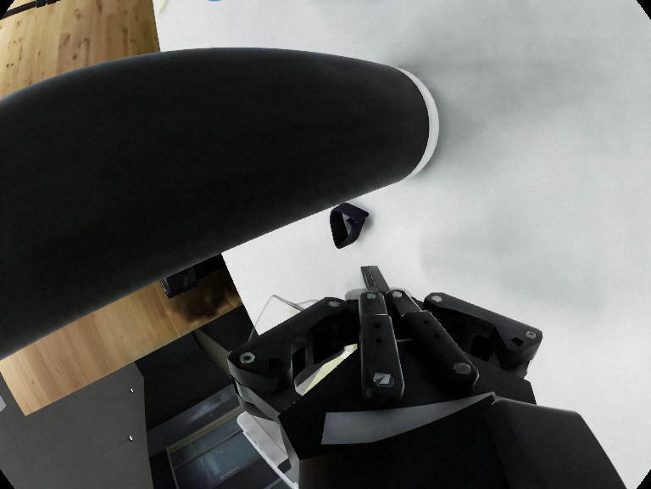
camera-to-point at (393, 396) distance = 6 cm
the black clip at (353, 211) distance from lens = 19 cm
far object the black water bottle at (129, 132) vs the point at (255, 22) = the point at (255, 22)
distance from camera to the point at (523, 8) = 7 cm
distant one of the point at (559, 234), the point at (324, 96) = the point at (559, 234)
